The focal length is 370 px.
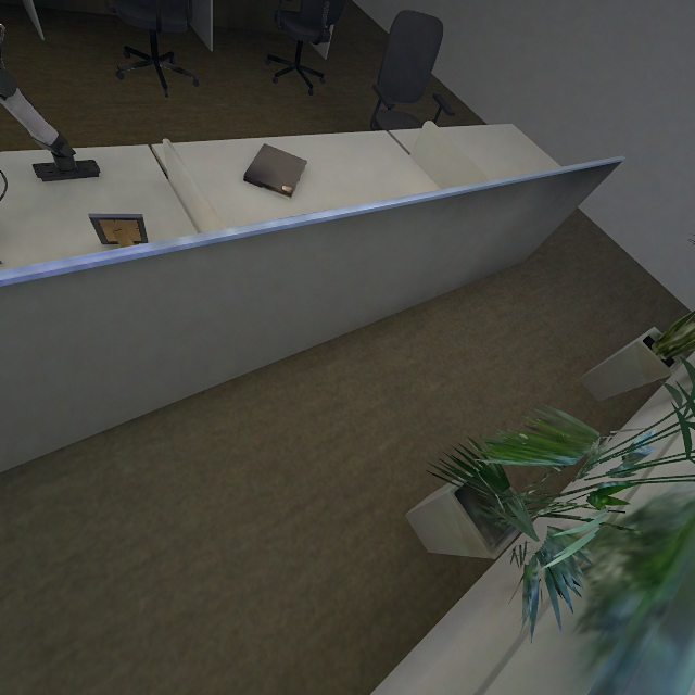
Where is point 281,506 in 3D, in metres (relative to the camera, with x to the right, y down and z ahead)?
(-0.303, 0.734, 1.696)

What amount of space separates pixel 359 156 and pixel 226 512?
6.357 ft

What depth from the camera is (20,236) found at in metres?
1.188

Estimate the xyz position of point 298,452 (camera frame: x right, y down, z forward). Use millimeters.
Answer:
(-249, 527, 1849)

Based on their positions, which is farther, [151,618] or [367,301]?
[367,301]

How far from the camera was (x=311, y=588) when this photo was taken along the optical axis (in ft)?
5.133

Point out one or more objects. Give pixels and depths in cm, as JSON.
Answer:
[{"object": "dark rectangular slab", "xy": [287, 172], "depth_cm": 173.5}, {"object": "white desk divider", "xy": [206, 218], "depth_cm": 126.8}]

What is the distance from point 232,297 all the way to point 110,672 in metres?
1.364

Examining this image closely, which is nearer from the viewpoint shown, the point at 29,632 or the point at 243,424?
the point at 29,632

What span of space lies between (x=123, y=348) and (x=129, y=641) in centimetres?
105.4

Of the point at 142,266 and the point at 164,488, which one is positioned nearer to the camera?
the point at 142,266

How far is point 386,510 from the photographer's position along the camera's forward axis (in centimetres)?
182.7

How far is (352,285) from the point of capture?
1.809m

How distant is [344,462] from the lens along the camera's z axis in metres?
1.894

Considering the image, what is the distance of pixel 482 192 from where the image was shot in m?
1.765

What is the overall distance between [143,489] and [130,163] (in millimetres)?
1360

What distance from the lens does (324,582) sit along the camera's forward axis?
1.589 meters

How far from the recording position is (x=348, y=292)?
185.3 centimetres
